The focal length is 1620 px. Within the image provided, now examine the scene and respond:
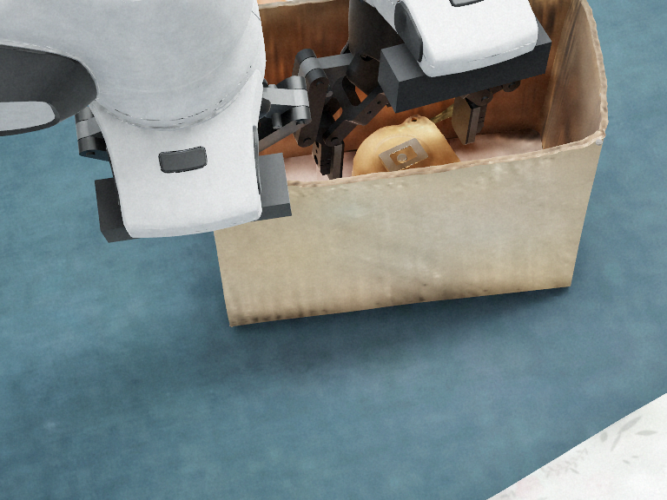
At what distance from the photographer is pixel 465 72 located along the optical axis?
2.841ft

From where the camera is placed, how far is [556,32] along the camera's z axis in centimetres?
101.3

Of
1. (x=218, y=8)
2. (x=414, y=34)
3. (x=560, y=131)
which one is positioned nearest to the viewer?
(x=218, y=8)

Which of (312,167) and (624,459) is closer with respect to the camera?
(624,459)

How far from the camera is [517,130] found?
109.8cm

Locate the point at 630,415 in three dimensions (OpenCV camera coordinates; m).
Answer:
(0.173, 0.096, 0.938)

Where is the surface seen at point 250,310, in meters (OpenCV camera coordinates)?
(-0.052, 0.038, 1.014)

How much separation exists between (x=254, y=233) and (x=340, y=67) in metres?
0.109

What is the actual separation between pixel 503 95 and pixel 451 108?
0.035 m

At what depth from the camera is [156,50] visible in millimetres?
640

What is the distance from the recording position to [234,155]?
73.6cm

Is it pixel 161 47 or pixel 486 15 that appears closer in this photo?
pixel 161 47

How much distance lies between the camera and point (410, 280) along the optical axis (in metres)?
1.010

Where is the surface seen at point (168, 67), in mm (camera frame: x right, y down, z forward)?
(-67, -74, 657)

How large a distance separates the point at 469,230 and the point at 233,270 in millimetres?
144

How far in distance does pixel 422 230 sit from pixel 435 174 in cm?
6.2

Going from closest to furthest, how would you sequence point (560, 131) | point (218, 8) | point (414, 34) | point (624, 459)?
point (218, 8) → point (414, 34) → point (624, 459) → point (560, 131)

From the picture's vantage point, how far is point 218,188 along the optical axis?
0.736 meters

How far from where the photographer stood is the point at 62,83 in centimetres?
65.2

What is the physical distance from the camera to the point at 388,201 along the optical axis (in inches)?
36.58

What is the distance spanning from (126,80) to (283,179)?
11.9 centimetres

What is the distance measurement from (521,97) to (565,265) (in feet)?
0.409

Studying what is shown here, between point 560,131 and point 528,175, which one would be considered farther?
point 560,131
